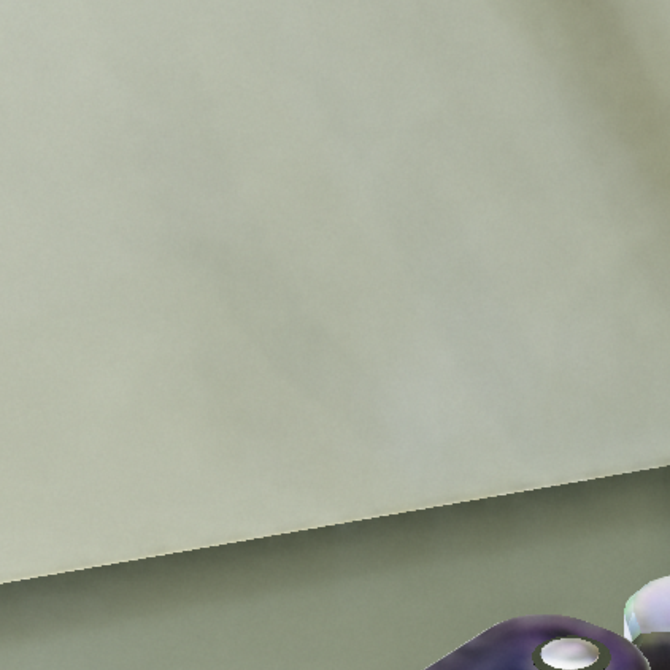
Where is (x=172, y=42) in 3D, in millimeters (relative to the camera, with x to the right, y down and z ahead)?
(-13, -24, 134)

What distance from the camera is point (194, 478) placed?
148 mm

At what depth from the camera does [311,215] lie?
14.1cm

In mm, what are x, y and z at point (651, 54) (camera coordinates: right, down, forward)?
(28, -25, 141)

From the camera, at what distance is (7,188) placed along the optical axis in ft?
0.45

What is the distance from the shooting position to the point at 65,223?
13.8 cm

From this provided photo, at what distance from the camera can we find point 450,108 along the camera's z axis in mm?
140

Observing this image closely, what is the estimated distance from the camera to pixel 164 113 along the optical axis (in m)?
0.14

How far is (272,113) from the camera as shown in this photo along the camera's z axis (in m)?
0.14

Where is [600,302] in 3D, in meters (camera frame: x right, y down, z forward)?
(0.025, -0.003, 0.149)

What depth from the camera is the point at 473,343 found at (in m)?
0.15

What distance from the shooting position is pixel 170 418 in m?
0.14
